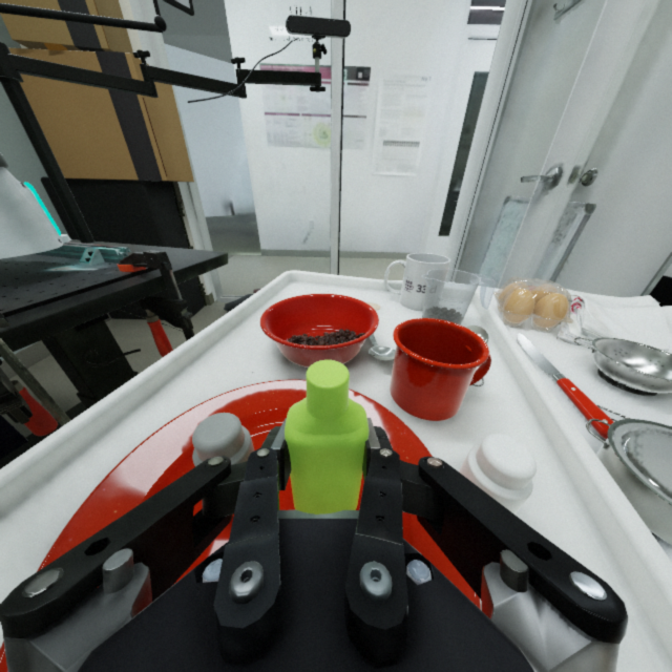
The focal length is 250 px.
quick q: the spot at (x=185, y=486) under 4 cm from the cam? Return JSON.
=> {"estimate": false}
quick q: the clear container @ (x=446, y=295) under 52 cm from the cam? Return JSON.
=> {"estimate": true}
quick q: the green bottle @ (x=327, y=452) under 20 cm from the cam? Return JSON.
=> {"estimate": true}
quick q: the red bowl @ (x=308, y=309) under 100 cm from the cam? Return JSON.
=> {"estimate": true}
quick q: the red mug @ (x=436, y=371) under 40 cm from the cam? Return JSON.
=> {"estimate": true}
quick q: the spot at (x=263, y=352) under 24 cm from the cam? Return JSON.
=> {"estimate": false}
